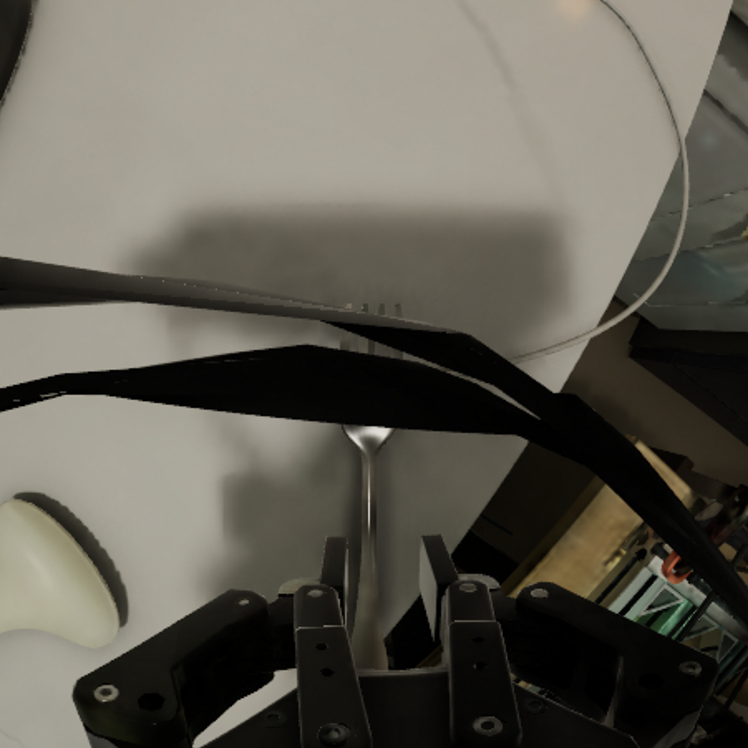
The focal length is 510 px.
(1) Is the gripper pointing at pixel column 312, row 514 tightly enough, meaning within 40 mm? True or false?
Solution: true
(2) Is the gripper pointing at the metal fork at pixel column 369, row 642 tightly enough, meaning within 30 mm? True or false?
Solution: false
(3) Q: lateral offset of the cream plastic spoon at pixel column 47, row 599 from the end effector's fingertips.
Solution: left by 164 mm
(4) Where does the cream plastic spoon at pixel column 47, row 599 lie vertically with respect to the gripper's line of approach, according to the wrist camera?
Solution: down by 56 mm
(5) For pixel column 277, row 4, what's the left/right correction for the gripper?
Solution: left by 45 mm
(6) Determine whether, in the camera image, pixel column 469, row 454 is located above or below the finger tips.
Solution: above
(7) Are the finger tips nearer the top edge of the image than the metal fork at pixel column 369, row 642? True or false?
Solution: true
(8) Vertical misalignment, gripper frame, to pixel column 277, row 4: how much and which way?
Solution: up by 228 mm
